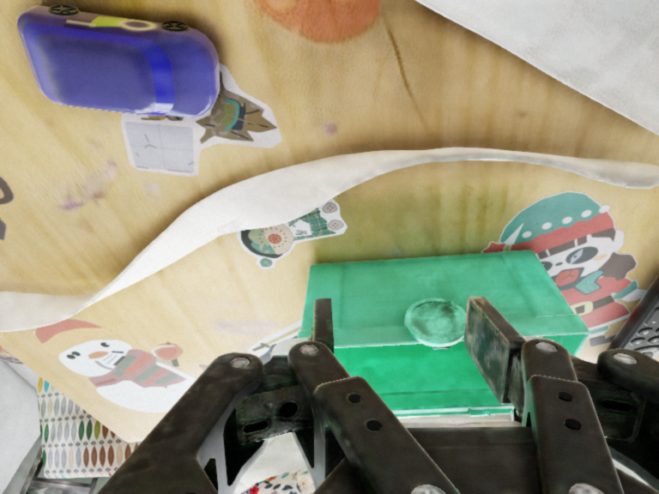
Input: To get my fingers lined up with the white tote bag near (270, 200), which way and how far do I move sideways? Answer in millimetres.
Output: Best guess: 54 millimetres to the left.
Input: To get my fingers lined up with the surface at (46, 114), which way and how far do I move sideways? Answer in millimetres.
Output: Best guess: 149 millimetres to the left.
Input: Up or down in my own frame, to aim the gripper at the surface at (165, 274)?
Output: It's down.
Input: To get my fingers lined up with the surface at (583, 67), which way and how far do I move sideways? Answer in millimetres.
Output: Best guess: 67 millimetres to the right.
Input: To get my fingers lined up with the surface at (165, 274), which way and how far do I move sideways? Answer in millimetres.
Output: Best guess: 125 millimetres to the left.
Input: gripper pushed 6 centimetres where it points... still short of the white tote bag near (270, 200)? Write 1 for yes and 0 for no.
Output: 0
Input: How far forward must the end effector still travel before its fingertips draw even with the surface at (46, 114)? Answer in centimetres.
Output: Close to 4.1 centimetres.
